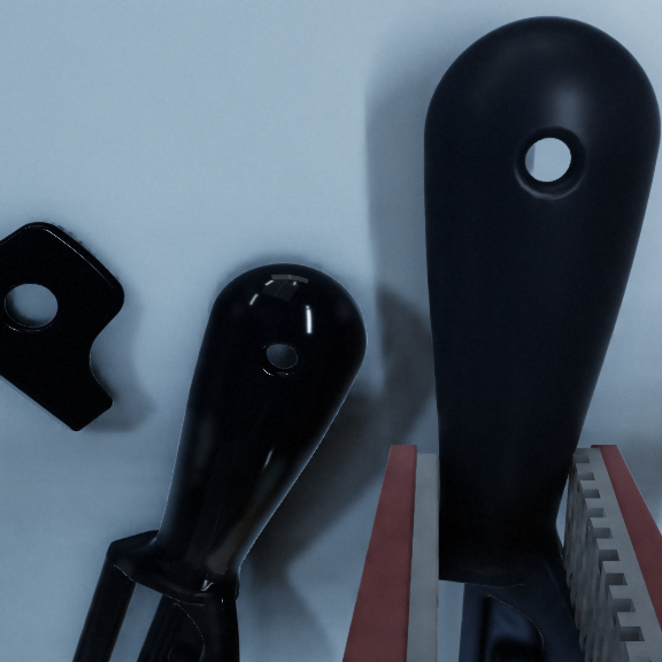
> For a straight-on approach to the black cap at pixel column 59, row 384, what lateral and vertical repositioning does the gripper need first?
3.0 inches left and 0.2 inches up
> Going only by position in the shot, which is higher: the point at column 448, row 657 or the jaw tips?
The jaw tips
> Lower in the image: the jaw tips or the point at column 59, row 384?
The jaw tips
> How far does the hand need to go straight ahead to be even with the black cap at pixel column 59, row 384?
Around 1.1 inches
